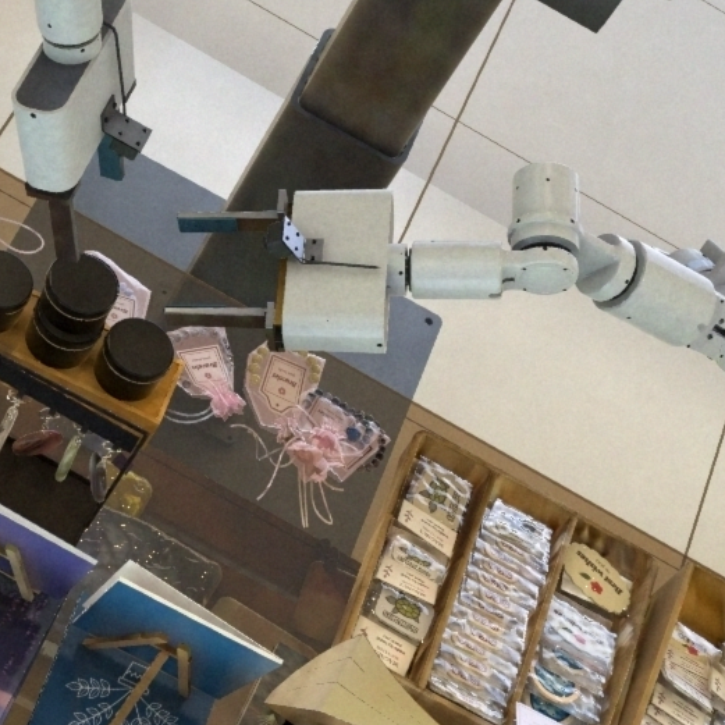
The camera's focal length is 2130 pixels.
Along the camera's viewing axis, point (365, 713) is 1.6 m out.
Looking through the camera, the blue display book located at (164, 610) is about 1.7 m away.
The range from the camera to the black candle lid located at (77, 283) is 1.9 m.
In camera coordinates, point (372, 70) has a depth of 2.2 m.
Comparing point (610, 196) with point (354, 617), the object at greater depth is point (610, 196).
The estimated depth of point (373, 233) from the camera is 1.9 m.
The segment joining the black candle lid located at (77, 283) and the blue display book located at (164, 610) has a length of 0.4 m.
In this image, the depth of point (643, 635) is roughly 2.1 m.
